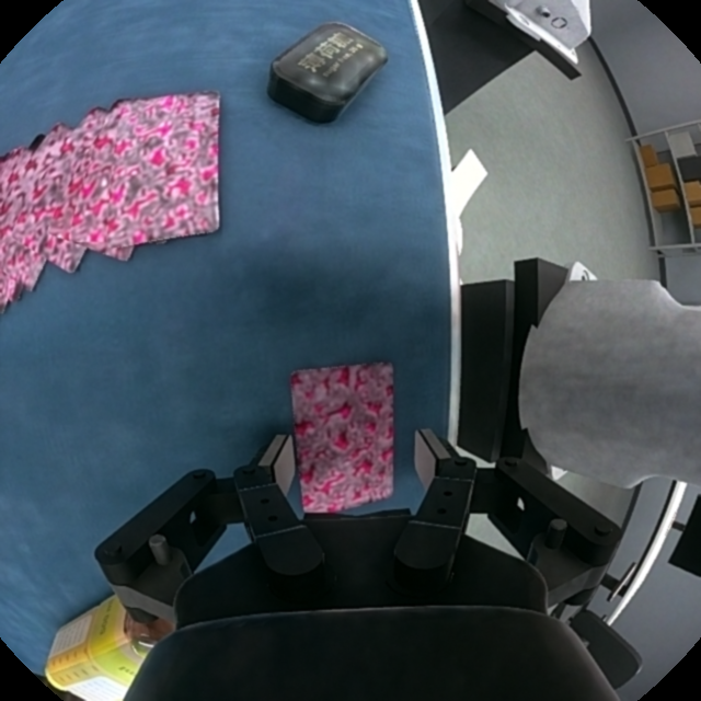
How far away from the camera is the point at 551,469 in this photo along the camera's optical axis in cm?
20.9

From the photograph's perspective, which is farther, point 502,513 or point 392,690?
point 502,513

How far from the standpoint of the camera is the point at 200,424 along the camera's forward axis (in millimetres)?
139

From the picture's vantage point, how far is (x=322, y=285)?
155mm

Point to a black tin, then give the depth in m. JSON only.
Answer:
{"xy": [315, 71], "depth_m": 0.116}

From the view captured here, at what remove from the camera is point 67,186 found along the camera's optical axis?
0.10m

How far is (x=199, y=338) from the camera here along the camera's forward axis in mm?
136

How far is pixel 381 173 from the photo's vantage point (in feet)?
0.53

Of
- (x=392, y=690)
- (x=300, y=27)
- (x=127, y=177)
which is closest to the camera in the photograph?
(x=392, y=690)

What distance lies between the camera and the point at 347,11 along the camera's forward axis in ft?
0.45

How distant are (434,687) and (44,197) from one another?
0.702ft

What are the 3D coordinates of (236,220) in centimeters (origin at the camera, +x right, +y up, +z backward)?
(-5.6, 6.3, -13.6)

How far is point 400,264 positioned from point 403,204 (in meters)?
0.04

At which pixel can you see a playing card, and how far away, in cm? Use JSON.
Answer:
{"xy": [176, 202], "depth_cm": 12.0}

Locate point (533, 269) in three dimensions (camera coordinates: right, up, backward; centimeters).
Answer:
(12.9, 5.6, -18.8)

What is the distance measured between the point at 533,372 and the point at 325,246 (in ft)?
0.50

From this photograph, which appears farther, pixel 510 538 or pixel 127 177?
pixel 127 177

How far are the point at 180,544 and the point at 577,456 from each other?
9.20 inches

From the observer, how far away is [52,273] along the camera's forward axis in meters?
0.10
